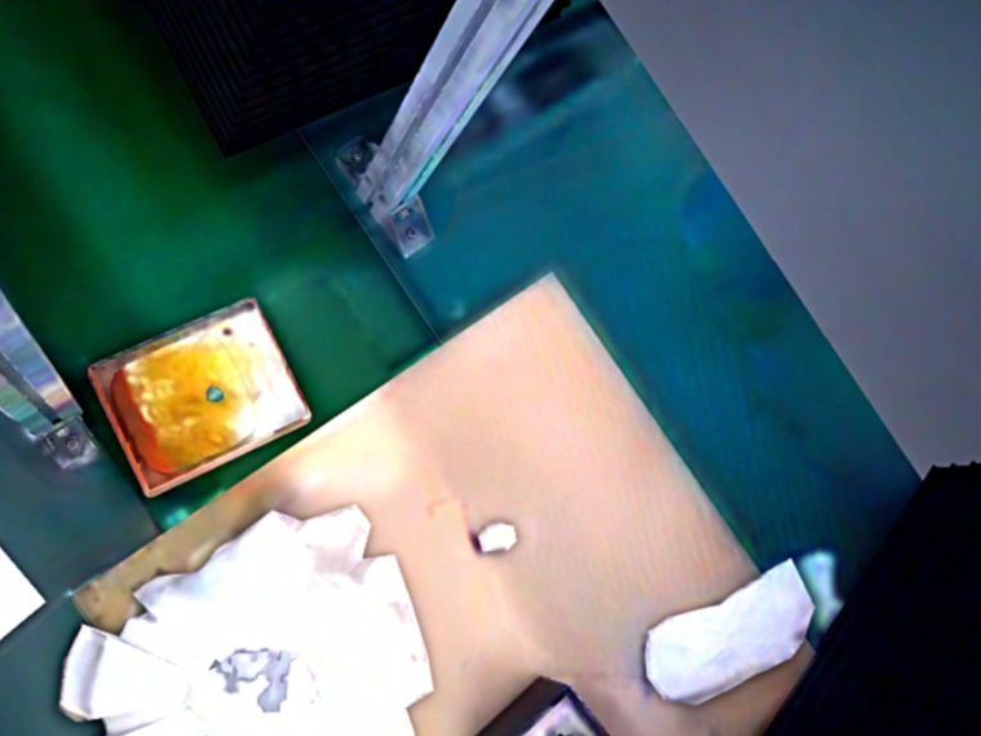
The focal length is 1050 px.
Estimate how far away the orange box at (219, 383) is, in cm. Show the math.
Physical size ≈ 15.9 cm
Opposite edges: (116, 433), (282, 354)
Size in the image = √((282 - 116)² + (433 - 354)²) = 184 px
Distance from the camera = focal length × physical size / size in the image = 1050 × 15.9 / 184 = 90.7 cm
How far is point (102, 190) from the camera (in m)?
0.93
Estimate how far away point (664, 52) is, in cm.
199.8
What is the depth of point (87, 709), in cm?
84.5
